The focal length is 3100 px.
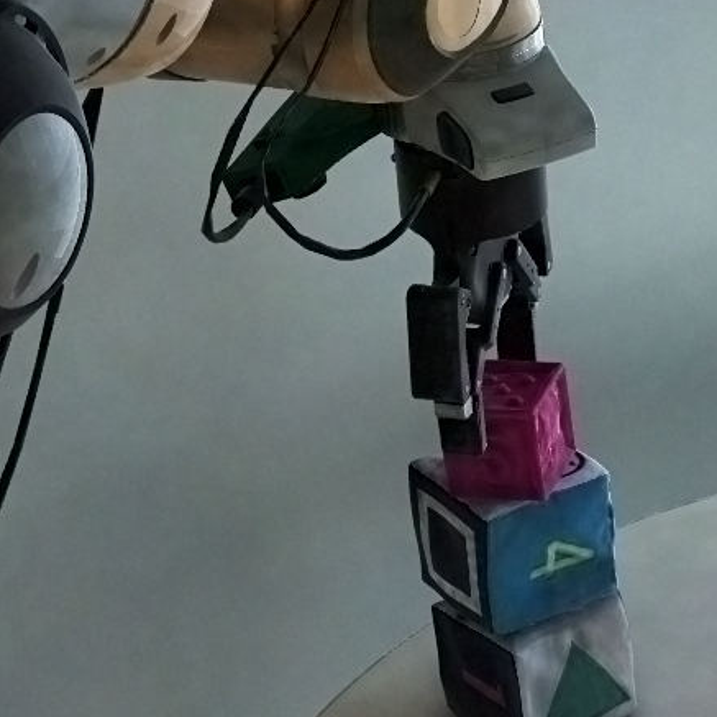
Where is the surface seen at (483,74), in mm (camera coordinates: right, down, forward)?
(60, -136, 1489)

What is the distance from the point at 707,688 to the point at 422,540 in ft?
0.612

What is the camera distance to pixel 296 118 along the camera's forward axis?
61.10 inches

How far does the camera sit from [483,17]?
1.430 metres

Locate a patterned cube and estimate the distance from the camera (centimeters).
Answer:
[566, 557], 164.4 centimeters

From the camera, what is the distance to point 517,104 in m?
1.476

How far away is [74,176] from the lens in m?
1.064

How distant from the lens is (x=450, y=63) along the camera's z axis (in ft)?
4.635

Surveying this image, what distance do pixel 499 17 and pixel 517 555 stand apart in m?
0.321

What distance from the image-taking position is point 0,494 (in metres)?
1.415

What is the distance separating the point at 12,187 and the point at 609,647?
2.357 ft

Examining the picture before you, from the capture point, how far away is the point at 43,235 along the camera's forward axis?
1051 millimetres

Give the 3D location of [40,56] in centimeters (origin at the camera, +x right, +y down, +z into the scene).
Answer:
(-10.9, -10.3, 106.6)

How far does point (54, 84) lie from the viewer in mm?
1063
